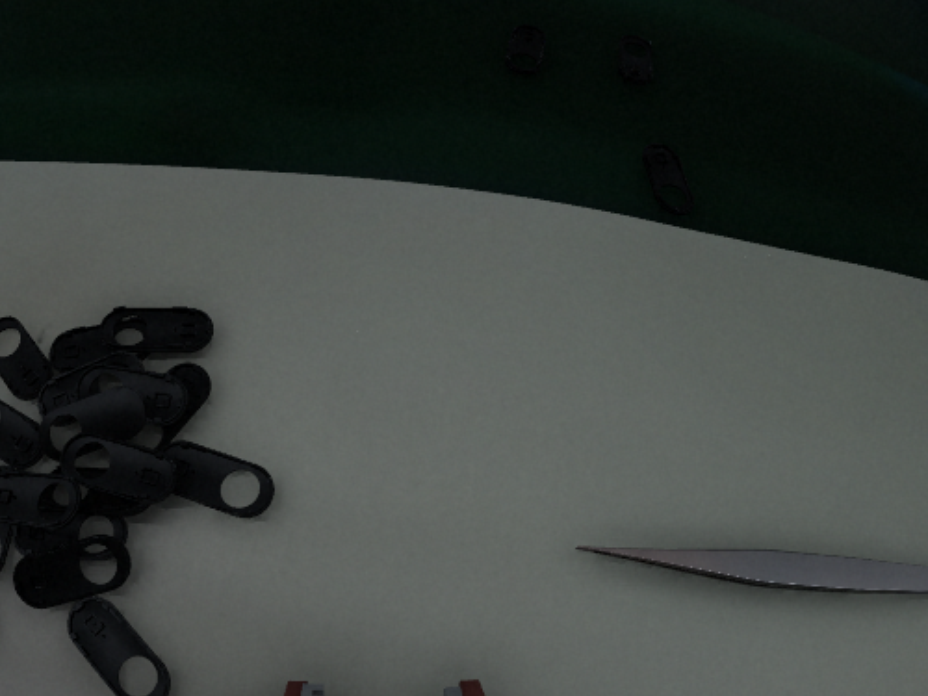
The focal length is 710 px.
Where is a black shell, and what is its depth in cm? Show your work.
Pixel: (201, 468)
Edge pixels: (205, 506), (224, 453)
Apparent size = √((224 - 205)² + (506 - 453)²) = 56 px
Actual size ≈ 1.4 cm
Depth = focal length · actual size / apparent size = 710 · 1.4 / 56 = 17.7 cm
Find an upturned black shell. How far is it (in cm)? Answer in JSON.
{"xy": [127, 405], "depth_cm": 17.5}
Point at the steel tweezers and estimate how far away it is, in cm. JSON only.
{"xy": [748, 563], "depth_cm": 15.6}
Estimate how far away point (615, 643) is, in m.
0.154
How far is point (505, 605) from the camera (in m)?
0.159
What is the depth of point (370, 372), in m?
0.188
